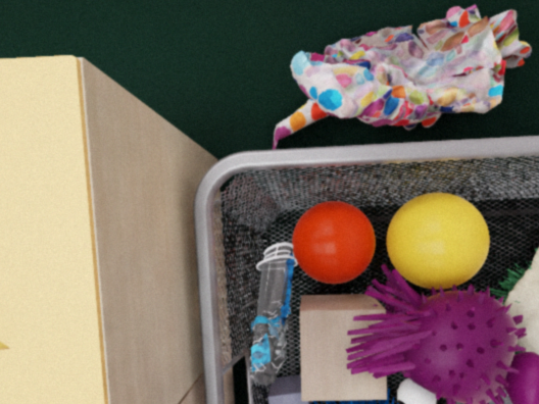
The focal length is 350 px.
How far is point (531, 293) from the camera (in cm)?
21.0
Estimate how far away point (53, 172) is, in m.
0.101
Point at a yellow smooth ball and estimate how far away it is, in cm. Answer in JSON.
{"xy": [444, 236], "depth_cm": 19.0}
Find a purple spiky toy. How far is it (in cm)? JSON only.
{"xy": [470, 335], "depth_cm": 17.4}
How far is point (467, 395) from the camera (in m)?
0.179
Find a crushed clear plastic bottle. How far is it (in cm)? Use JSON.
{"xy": [270, 298], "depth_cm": 20.5}
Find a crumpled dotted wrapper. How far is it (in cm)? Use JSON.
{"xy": [474, 65], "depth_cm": 19.8}
